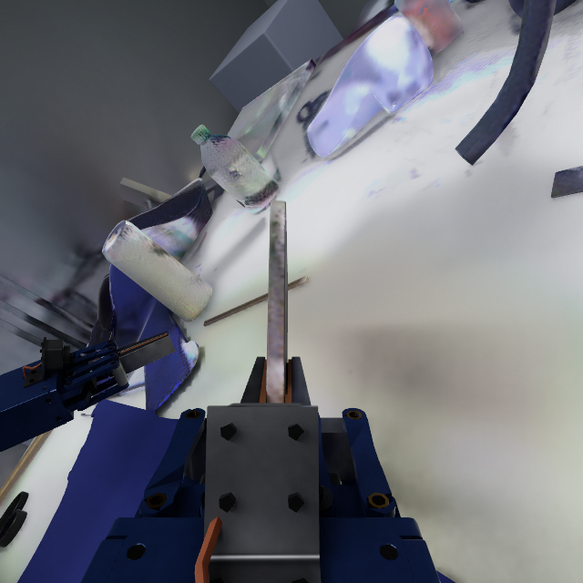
Could you work out the distance between the surface at 333,319 and the translucent bottle located at 230,163? [meters]
roughly 0.394m
Range to the translucent bottle located at 230,163? [meters]
0.722m, roughly.
I'm trying to figure out if the surface at 333,319 or the surface at 487,382 is closer to the camera. Which?
It looks like the surface at 487,382 is nearer.
Tell me how far into the scene the surface at 411,58 sits, measured from the camera. [meters]
Approximately 0.633m.
depth from camera for the surface at 308,260
[meters]
0.575m, roughly.
I need to know which is nearer the camera, the surface at 374,544 or the surface at 444,303.
The closer one is the surface at 374,544.
So is the surface at 240,177 further from the camera than 0.3m, would you say? Yes or no?
Yes.
Determine the distance from the surface at 444,303 to the surface at 411,58. [meters]
Approximately 0.451m.
